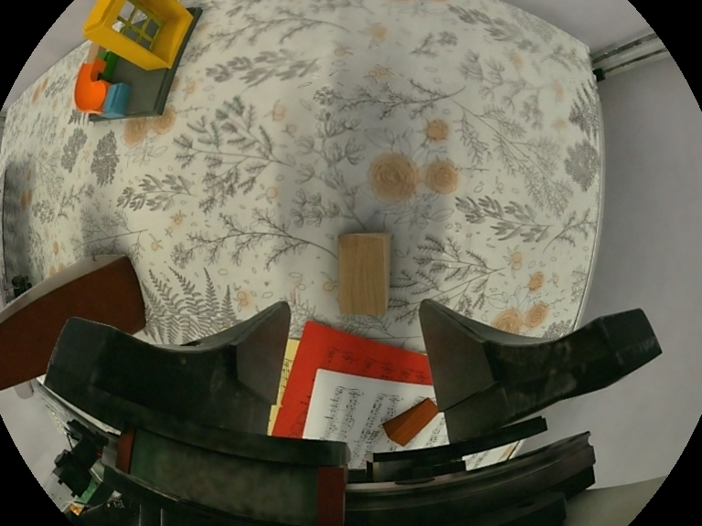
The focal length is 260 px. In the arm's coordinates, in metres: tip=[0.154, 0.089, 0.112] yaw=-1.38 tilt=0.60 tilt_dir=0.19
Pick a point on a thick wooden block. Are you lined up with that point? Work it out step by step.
Thick wooden block: pixel (369, 284)
Spot straight below the gripper: (353, 273)
Error right in the picture ≈ 0.012 m
Error up in the picture ≈ -0.008 m
Picture right, in the arm's axes = (cos(yaw), sin(yaw)) = (cos(-1.38), sin(-1.38)) = (0.190, -0.982)
Picture up, in the arm's axes = (-sin(yaw), cos(yaw)) = (0.982, 0.190)
Move = error right × picture right + error up × picture up = 0.012 × (0.190, -0.982) + (-0.008) × (0.982, 0.190) = (-0.006, -0.013) m
Target = tip + move = (0.154, 0.089) + (-0.006, -0.013) = (0.148, 0.076) m
Length of the move = √((-0.006)² + (-0.013)²) = 0.014 m
Lined up (within 0.02 m)? 0.014 < 0.02, so yes
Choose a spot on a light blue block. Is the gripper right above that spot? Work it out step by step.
Light blue block: pixel (113, 100)
Spot straight below the gripper: (353, 273)
Error right in the picture ≈ -0.226 m
Error up in the picture ≈ 0.173 m
Picture right, in the arm's axes = (cos(yaw), sin(yaw)) = (cos(-1.38), sin(-1.38)) = (0.190, -0.982)
Picture up, in the arm's axes = (-sin(yaw), cos(yaw)) = (0.982, 0.190)
Move = error right × picture right + error up × picture up = -0.226 × (0.190, -0.982) + 0.173 × (0.982, 0.190) = (0.127, 0.255) m
Target = tip + move = (0.154, 0.089) + (0.127, 0.255) = (0.281, 0.344) m
Length of the move = √(0.127² + 0.255²) = 0.285 m
Lined up (within 0.02 m)? 0.285 ≥ 0.02, so no
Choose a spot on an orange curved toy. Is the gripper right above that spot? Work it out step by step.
Orange curved toy: pixel (99, 104)
Spot straight below the gripper: (353, 273)
Error right in the picture ≈ -0.245 m
Error up in the picture ≈ 0.174 m
Picture right, in the arm's axes = (cos(yaw), sin(yaw)) = (cos(-1.38), sin(-1.38)) = (0.190, -0.982)
Picture up, in the arm's axes = (-sin(yaw), cos(yaw)) = (0.982, 0.190)
Move = error right × picture right + error up × picture up = -0.245 × (0.190, -0.982) + 0.174 × (0.982, 0.190) = (0.124, 0.274) m
Target = tip + move = (0.154, 0.089) + (0.124, 0.274) = (0.278, 0.363) m
Length of the move = √(0.124² + 0.274²) = 0.301 m
Lined up (within 0.02 m)? 0.301 ≥ 0.02, so no
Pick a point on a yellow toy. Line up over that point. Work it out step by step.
Yellow toy: pixel (159, 47)
Spot straight below the gripper: (353, 273)
Error right in the picture ≈ -0.186 m
Error up in the picture ≈ 0.225 m
Picture right, in the arm's axes = (cos(yaw), sin(yaw)) = (cos(-1.38), sin(-1.38)) = (0.190, -0.982)
Picture up, in the arm's axes = (-sin(yaw), cos(yaw)) = (0.982, 0.190)
Move = error right × picture right + error up × picture up = -0.186 × (0.190, -0.982) + 0.225 × (0.982, 0.190) = (0.186, 0.225) m
Target = tip + move = (0.154, 0.089) + (0.186, 0.225) = (0.340, 0.314) m
Length of the move = √(0.186² + 0.225²) = 0.292 m
Lined up to begin with (within 0.02 m)? 0.292 ≥ 0.02, so no
